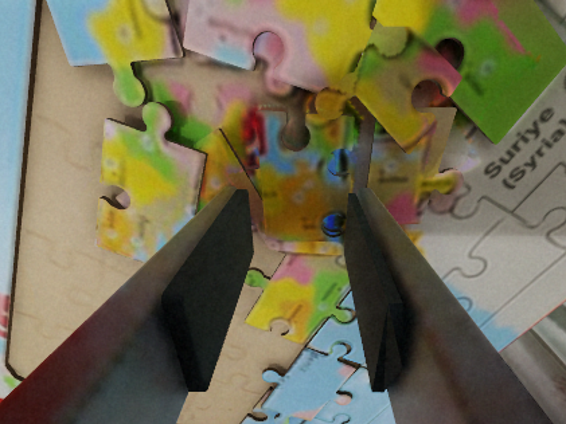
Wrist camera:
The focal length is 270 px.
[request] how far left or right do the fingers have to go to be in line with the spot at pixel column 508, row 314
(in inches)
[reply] 3.5 right
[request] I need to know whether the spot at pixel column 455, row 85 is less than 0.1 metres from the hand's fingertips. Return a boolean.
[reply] true
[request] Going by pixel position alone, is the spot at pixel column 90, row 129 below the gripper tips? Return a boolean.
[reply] false
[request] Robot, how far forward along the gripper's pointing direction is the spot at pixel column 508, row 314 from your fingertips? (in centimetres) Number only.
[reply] 1.4
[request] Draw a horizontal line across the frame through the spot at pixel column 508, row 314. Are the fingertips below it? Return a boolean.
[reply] false
